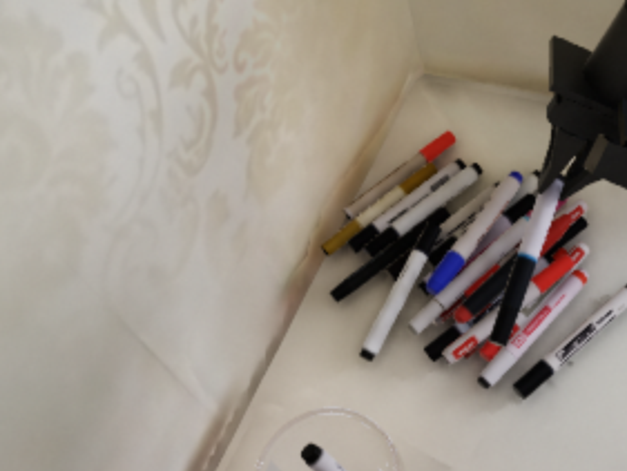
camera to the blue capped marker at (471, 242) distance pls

Close to 80.3 cm.

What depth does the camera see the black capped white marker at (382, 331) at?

Roughly 79.5 cm from the viewpoint.

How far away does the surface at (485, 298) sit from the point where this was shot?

The depth is 76.5 cm.

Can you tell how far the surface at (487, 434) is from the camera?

It's about 73.5 cm away.

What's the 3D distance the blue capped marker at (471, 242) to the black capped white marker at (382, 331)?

Looks like 11.3 cm.

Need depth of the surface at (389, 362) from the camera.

About 79.4 cm.

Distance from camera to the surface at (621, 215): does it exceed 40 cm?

Yep

